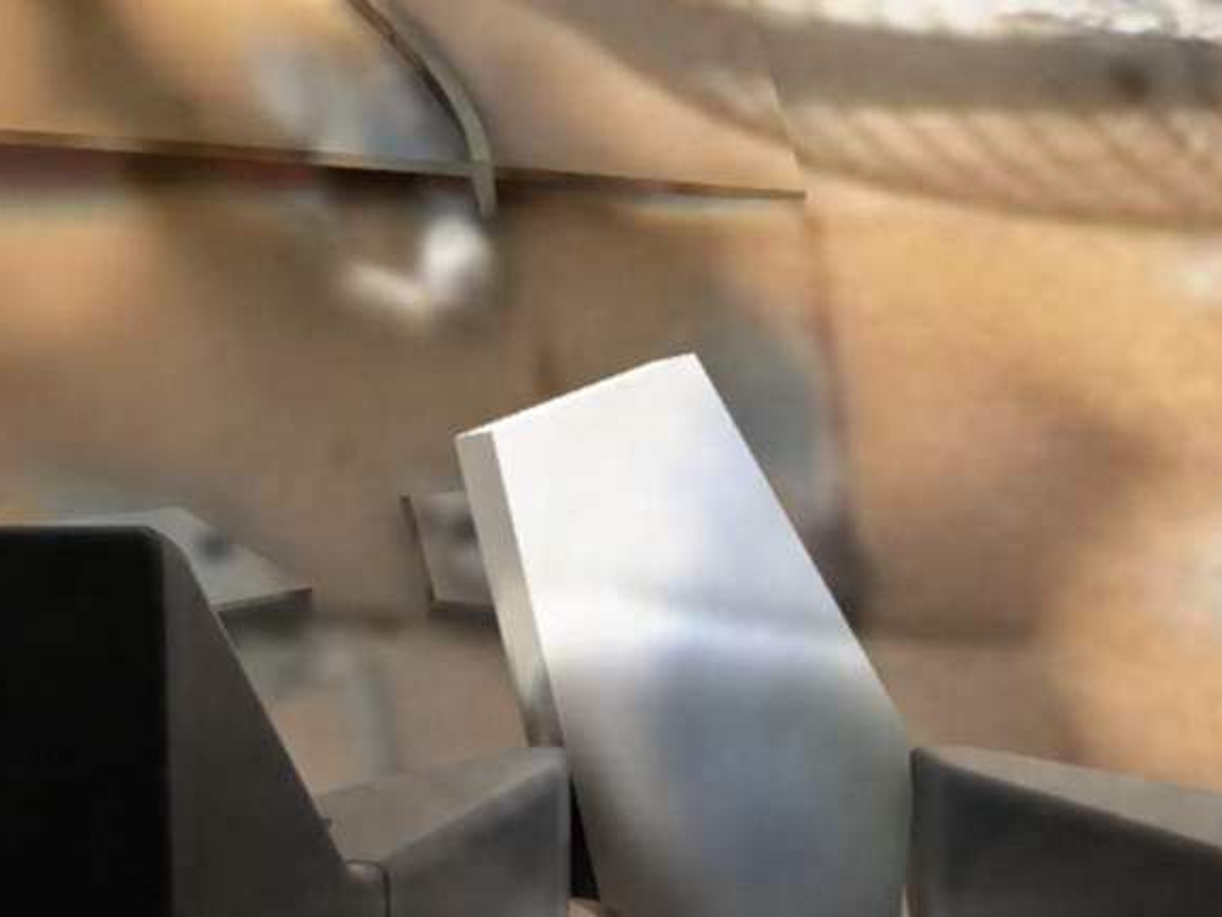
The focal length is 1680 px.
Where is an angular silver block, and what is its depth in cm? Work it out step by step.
Pixel: (595, 502)
Endpoints: (520, 711), (845, 619)
Span in pixels = sqrt((845 - 520)^2 + (711 - 619)^2) = 338 px
True span ≈ 2.4 cm
Depth = focal length * true span / span in pixels = 1680 * 2.4 / 338 = 11.9 cm
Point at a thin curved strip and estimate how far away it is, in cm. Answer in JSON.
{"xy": [482, 177], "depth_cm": 29.0}
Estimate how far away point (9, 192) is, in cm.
29.7
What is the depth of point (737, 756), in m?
0.111
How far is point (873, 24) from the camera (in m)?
0.325
